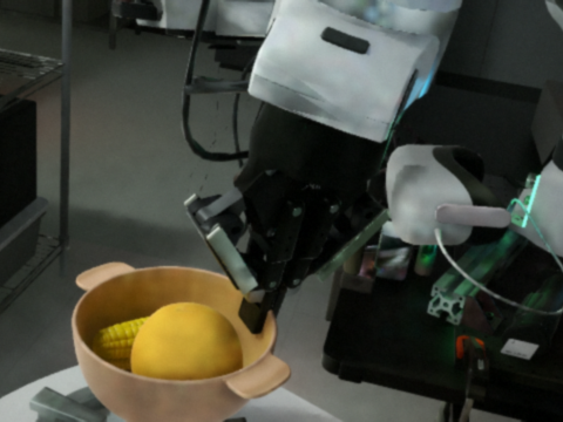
The camera is separated from the headset at [459, 198] by 91 cm.
The camera is separated from pixel [493, 109] by 182 cm.
The camera is separated from pixel [326, 171] by 40 cm.
The camera is separated from pixel [475, 217] by 90 cm.
The camera is separated from pixel [507, 138] by 164 cm.
